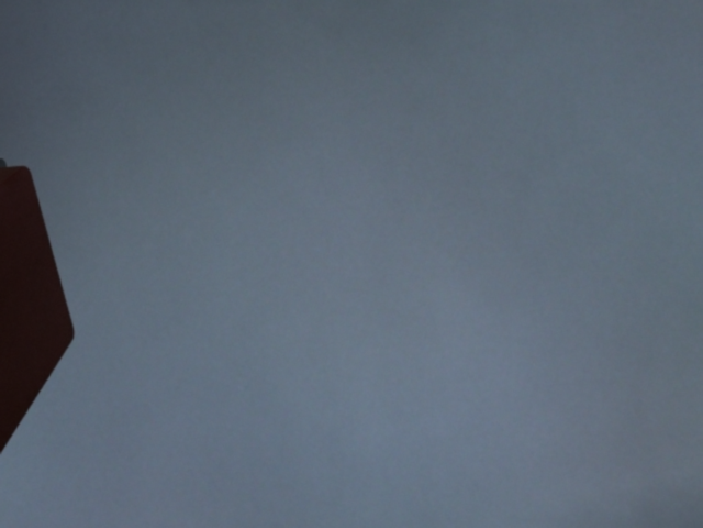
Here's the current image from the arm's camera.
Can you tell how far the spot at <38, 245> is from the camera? 0.077 m.
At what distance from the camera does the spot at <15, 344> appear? 0.071 m.
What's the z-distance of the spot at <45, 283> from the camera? 0.078 m.
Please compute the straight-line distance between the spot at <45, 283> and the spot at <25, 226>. 0.007 m.
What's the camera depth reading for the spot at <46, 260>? 0.079 m.
